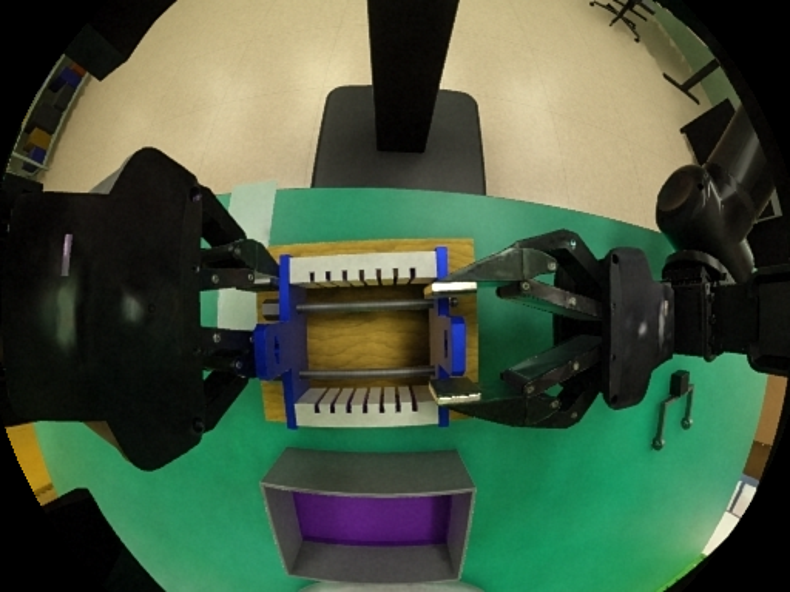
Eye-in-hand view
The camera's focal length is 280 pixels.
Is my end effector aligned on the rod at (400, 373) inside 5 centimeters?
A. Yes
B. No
B.
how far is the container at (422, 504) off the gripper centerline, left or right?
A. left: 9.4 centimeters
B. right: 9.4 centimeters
B.
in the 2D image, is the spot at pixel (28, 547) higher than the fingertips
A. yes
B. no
B.
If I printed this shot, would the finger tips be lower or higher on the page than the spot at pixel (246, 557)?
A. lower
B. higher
B.
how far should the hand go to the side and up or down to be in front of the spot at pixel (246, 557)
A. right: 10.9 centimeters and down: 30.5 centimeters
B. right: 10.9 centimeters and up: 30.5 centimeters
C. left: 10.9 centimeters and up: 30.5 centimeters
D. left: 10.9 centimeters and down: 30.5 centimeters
D.
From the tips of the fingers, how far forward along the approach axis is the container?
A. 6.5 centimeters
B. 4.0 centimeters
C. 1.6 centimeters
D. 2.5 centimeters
A.
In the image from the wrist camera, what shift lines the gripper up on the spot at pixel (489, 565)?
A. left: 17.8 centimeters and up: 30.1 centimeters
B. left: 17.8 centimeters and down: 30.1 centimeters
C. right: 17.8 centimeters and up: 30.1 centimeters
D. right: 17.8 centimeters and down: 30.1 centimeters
D.
